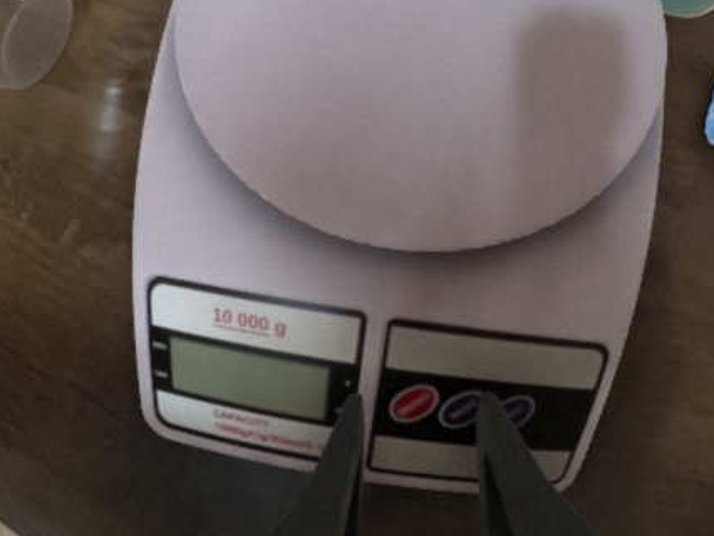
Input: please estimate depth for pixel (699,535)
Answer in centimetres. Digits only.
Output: 15.1
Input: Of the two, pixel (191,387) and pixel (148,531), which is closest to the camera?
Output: pixel (191,387)
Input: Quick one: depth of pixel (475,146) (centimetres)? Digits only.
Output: 10.7
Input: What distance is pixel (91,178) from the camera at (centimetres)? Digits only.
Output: 15.5
